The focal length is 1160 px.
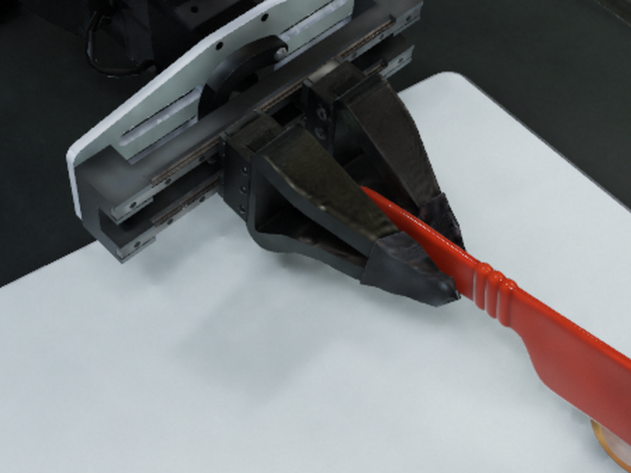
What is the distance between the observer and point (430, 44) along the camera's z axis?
0.59m

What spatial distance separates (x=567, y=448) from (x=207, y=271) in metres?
0.17

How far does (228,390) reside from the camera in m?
0.44

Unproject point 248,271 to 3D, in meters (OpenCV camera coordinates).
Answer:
(-0.028, 0.015, 0.480)

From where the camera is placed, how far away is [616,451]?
39.4 centimetres

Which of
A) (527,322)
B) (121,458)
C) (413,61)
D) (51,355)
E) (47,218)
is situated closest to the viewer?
(527,322)

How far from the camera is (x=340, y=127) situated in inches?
16.58

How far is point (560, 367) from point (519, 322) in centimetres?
2.0

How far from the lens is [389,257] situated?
39.0 cm

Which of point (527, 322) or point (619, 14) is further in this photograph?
point (619, 14)

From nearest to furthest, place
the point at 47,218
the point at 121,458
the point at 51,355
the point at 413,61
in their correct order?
the point at 121,458
the point at 51,355
the point at 47,218
the point at 413,61

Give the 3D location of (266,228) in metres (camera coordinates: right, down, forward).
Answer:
(-0.018, -0.003, 0.426)

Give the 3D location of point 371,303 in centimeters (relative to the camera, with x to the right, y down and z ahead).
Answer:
(2.2, 2.7, 46.2)

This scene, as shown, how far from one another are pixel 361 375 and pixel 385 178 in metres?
0.08

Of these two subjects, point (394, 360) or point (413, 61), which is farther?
point (413, 61)

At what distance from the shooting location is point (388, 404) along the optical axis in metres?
0.43

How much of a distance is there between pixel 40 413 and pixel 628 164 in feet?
0.90

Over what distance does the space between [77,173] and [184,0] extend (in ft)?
0.24

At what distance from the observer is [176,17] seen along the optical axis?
0.41 m

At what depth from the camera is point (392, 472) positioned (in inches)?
16.05

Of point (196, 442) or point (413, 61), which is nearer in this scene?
point (196, 442)

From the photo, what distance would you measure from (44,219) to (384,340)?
0.561 feet

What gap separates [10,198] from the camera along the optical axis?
20.98 inches
